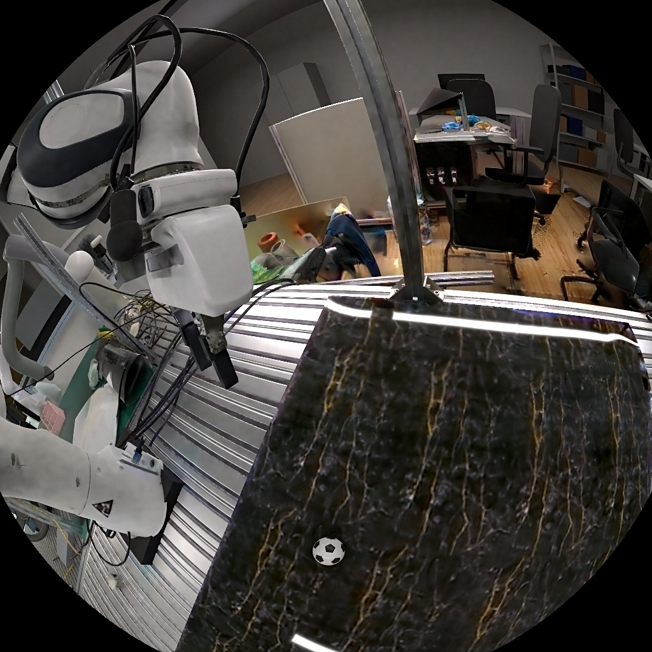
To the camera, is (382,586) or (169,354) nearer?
(382,586)

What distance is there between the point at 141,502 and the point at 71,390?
1138mm

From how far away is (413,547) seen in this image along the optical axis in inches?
7.59

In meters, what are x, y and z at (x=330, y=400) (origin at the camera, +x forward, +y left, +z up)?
(0.349, -0.007, -0.107)

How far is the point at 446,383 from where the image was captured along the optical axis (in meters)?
0.306

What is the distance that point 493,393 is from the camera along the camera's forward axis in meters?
0.271

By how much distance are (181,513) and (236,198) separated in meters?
0.463

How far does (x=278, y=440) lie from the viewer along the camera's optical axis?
0.331 meters

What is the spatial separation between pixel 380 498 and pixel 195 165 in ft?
1.280

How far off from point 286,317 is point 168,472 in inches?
14.79

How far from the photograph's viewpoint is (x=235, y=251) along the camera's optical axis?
0.500ft

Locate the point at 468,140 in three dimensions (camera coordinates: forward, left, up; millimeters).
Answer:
(979, -800, 1038)

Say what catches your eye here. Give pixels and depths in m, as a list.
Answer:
- soccer ball (322, 552): 0.191 m

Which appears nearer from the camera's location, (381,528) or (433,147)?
(381,528)

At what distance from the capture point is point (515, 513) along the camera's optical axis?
0.560ft

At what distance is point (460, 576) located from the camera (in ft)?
0.486

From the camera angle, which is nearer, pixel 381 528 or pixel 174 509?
pixel 381 528

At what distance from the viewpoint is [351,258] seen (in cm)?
102.0
